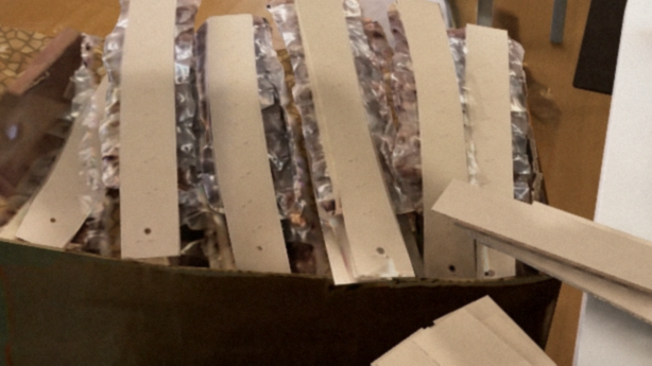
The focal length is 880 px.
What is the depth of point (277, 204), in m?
0.676
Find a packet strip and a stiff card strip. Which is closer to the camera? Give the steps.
Packet strip: at (157, 37), depth ~ 75.8 cm
Stiff card strip: at (483, 214), depth ~ 61.7 cm
Depths: 61.7 < 75.8
Closer: stiff card strip
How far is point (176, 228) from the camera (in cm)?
63.1
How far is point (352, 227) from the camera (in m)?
0.633
